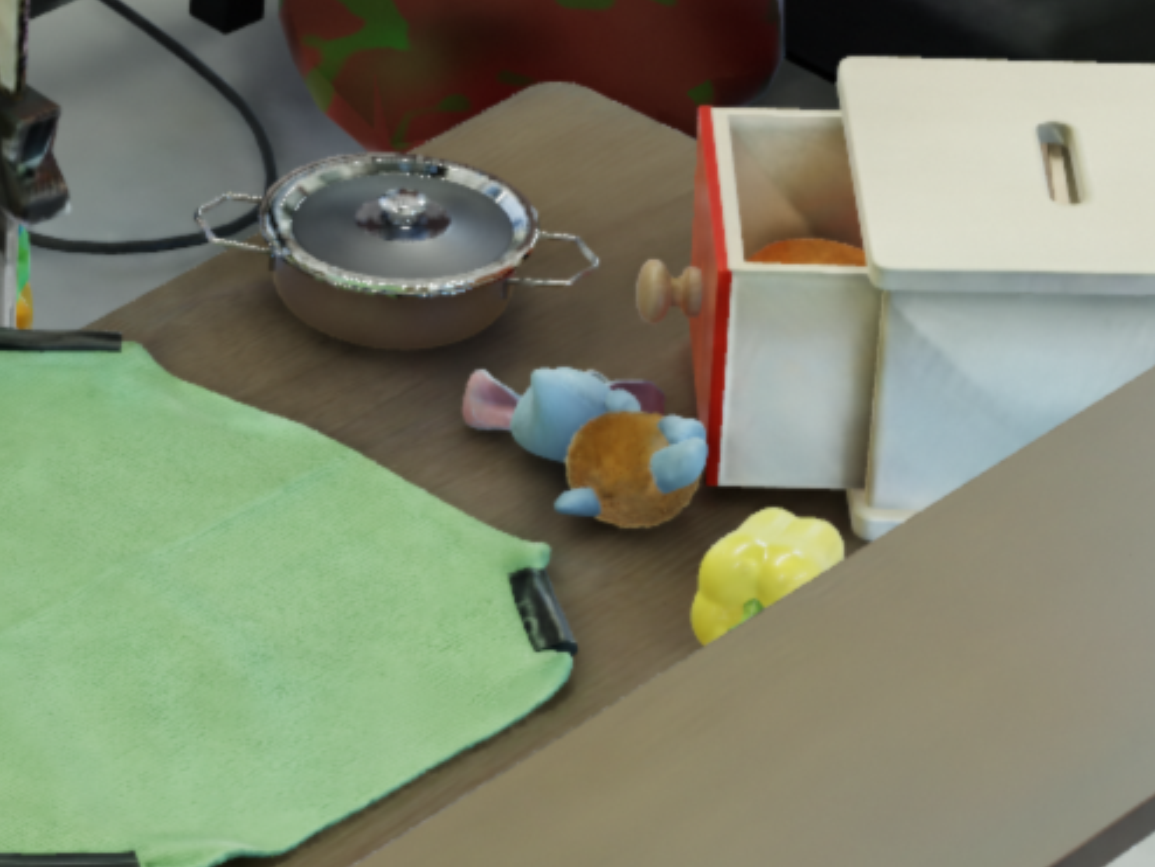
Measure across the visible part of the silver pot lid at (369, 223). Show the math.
True size ≈ 9.8 cm
Opposite edges: (266, 223), (540, 223)
Apparent size = 540 − 266 = 274 px
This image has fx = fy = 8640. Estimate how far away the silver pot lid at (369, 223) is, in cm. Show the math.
Depth = focal length × true size ÷ apparent size = 8640 × 9.8 ÷ 274 = 309.0 cm
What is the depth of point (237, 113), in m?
4.592
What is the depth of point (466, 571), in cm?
297.0
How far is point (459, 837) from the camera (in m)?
2.616
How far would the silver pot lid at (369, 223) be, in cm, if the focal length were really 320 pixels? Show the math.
Depth = focal length × true size ÷ apparent size = 320 × 9.8 ÷ 274 = 11.4 cm
